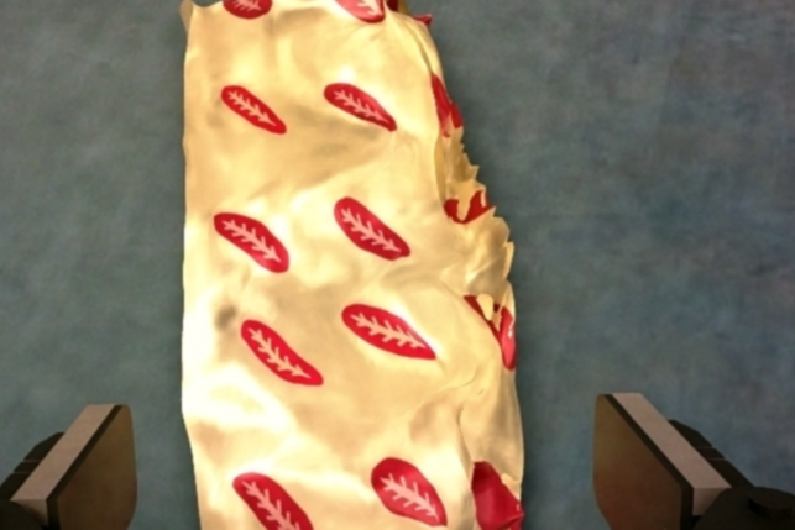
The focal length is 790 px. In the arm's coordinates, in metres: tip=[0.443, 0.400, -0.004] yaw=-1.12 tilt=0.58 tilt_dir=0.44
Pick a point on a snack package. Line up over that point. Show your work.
Snack package: pixel (356, 178)
Going straight down, the gripper lands at: (360, 448)
Gap right in the image ≈ 0.001 m
Gap up in the image ≈ 0.069 m
Image right, in the arm's axes = (cos(yaw), sin(yaw)) = (cos(-1.12), sin(-1.12)) = (0.436, -0.900)
Image up, in the arm's axes = (-sin(yaw), cos(yaw)) = (0.900, 0.436)
Move = gap right · image right + gap up · image up = 0.001 · (0.436, -0.900) + 0.069 · (0.900, 0.436) = (0.063, 0.029) m
Target = tip + move = (0.443, 0.400) + (0.063, 0.029) = (0.506, 0.429) m
Length of the move = √(0.063² + 0.029²) = 0.069 m
Lined up already (within 0.02 m)? 0.069 ≥ 0.02, so no
